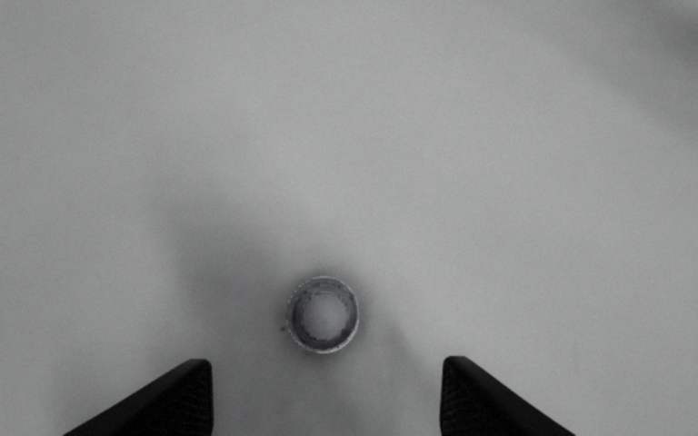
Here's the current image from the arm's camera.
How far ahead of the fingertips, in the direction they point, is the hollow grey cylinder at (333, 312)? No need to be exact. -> 5 cm
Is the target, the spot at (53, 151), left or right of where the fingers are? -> Left
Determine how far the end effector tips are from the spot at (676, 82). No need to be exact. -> 30 cm
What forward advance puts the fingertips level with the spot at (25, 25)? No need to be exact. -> 18 cm
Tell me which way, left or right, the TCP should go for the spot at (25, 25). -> Left
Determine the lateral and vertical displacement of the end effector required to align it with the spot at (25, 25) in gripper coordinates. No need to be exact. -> 25 cm left; 17 cm up
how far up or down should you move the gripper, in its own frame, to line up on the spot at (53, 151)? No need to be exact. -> 7 cm up
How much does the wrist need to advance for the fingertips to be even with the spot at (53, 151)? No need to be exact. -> 11 cm
